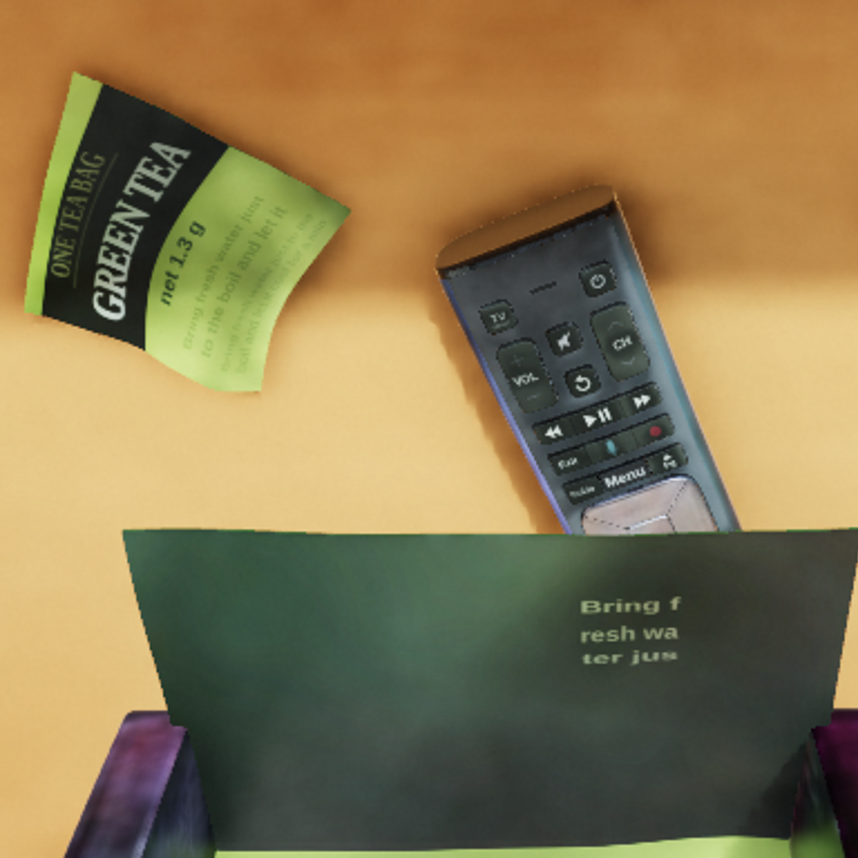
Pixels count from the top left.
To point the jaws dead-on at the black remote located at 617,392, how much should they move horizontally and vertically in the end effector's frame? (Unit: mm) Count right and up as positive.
+24, -48

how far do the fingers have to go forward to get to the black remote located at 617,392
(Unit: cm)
19

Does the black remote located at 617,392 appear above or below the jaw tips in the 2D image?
above

